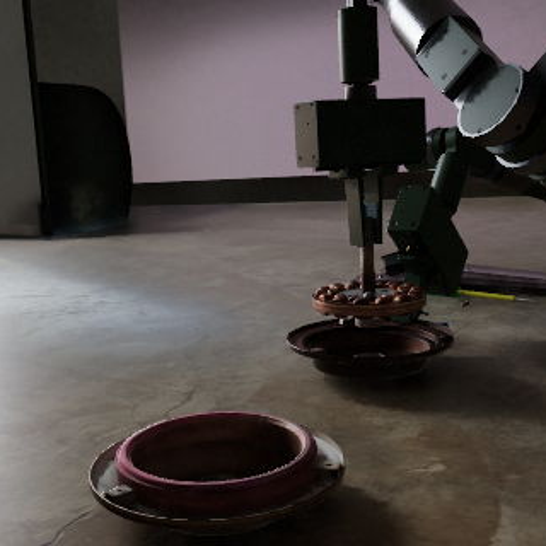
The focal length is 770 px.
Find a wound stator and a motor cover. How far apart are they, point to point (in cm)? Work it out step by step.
Wound stator: at (369, 307), depth ≈ 83.2 cm
Motor cover: at (210, 468), depth ≈ 64.5 cm
Difference in the image plane ≈ 21.2 cm
Depth difference = 83.2 − 64.5 = 18.7 cm
Straight-line distance = √(difference in the image plane² + depth difference²) = √(21.2² + 18.7²) = 28.3 cm
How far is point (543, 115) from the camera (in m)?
0.57
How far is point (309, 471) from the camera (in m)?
0.55
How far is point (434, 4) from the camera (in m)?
0.69
